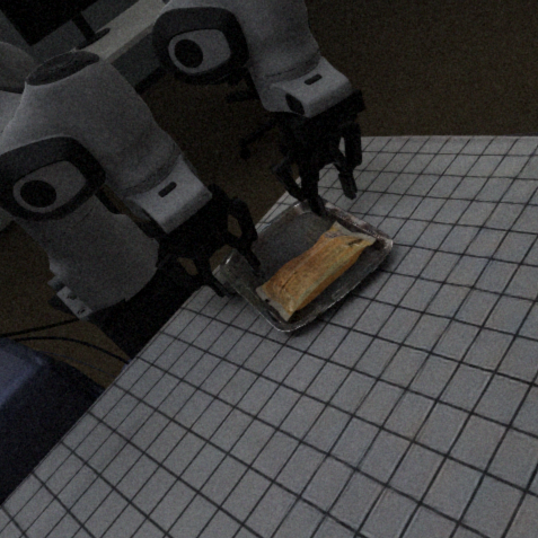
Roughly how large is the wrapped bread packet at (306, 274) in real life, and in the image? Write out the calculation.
Physical size ≈ 14.9 cm
Opposite edges: (270, 305), (357, 232)
Size in the image = √((357 − 270)² + (305 − 232)²) = 114 px
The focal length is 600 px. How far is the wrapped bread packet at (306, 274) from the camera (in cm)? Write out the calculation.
Distance = focal length × physical size ÷ size in the image = 600 × 14.9 ÷ 114 = 78.4 cm
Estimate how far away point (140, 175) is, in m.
0.63
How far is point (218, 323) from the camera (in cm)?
82.2
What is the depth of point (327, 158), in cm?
79.8
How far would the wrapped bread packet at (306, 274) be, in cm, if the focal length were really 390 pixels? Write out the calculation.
Distance = focal length × physical size ÷ size in the image = 390 × 14.9 ÷ 114 = 51.0 cm
